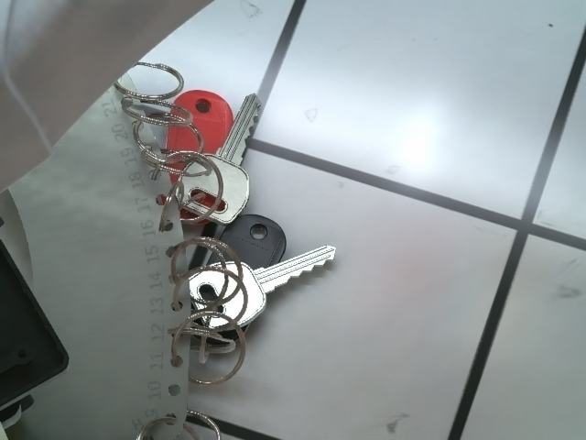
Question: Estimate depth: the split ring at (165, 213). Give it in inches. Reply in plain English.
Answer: The distance from the camera to the split ring at (165, 213) comes out to 29.7in.

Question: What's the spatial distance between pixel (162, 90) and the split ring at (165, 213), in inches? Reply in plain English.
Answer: The distance from pixel (162, 90) to the split ring at (165, 213) is 2.8in.

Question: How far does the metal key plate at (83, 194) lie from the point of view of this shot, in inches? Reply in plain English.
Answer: The metal key plate at (83, 194) is at a depth of 30.0in.

